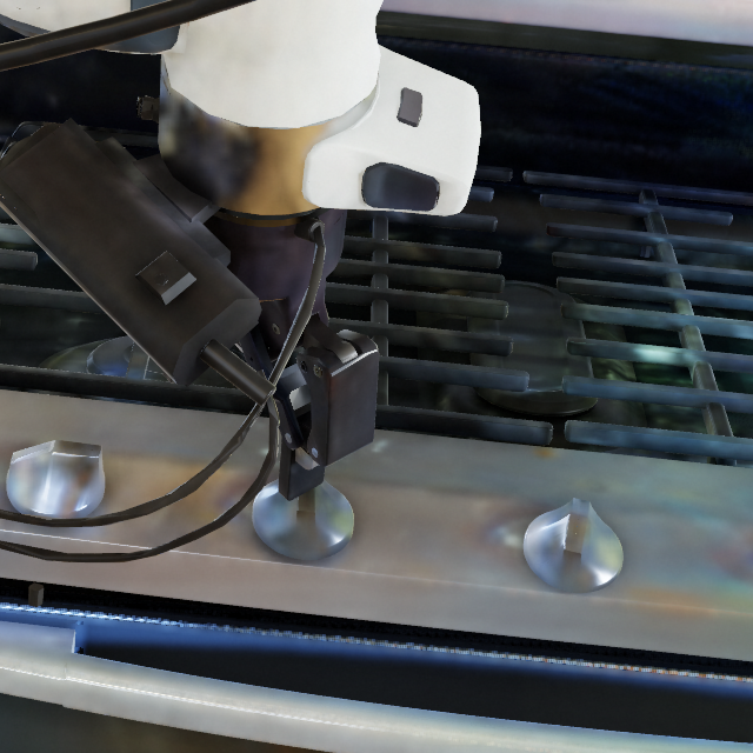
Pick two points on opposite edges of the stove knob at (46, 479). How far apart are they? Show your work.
Actual size ≈ 4.6 cm
Opposite edges: (7, 479), (104, 479)
Size in pixels = 104 - 7 = 97 px
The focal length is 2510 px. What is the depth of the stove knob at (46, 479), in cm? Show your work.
Depth = focal length · actual size / size in pixels = 2510 · 4.6 / 97 = 119.0 cm
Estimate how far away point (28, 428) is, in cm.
123.0
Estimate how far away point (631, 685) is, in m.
1.203
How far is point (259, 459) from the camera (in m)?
1.220
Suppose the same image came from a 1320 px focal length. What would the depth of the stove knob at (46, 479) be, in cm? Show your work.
Depth = focal length · actual size / size in pixels = 1320 · 4.6 / 97 = 62.6 cm
